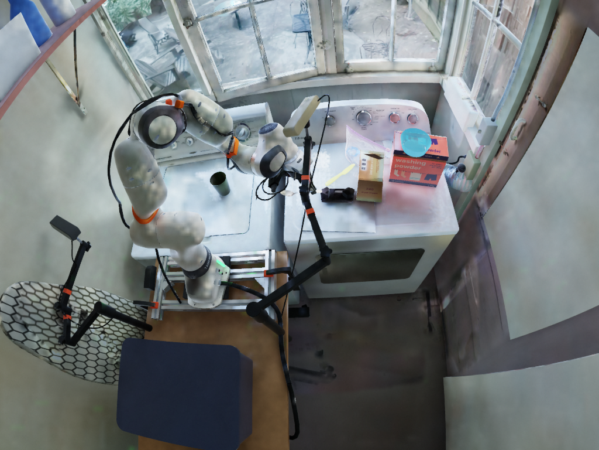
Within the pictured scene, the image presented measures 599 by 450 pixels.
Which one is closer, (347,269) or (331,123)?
(331,123)

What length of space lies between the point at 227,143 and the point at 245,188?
1.472 ft

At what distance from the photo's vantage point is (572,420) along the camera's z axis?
0.467m

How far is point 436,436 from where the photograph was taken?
1.440 meters

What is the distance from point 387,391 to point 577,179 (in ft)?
5.190

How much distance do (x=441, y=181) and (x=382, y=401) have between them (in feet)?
4.389

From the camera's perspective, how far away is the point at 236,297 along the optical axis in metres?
1.134

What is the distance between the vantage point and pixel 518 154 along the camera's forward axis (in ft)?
2.836

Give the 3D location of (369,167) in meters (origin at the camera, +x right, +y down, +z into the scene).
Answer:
(0.277, -0.228, 1.171)

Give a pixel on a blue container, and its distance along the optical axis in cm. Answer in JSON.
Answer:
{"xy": [415, 137], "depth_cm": 109.4}

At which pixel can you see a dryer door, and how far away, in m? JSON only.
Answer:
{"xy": [352, 263], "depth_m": 1.409}

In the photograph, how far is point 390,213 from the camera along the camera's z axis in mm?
1209

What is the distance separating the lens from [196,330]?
108.6cm

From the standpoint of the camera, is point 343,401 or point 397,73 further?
point 343,401

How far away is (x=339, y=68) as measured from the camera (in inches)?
55.57

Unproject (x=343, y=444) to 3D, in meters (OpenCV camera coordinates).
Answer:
(0.266, 1.336, 1.514)

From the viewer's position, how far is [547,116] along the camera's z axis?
2.173ft

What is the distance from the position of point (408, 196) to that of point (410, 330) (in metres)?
1.018

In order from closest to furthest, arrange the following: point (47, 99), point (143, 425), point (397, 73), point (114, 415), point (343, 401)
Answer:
point (143, 425), point (47, 99), point (114, 415), point (397, 73), point (343, 401)
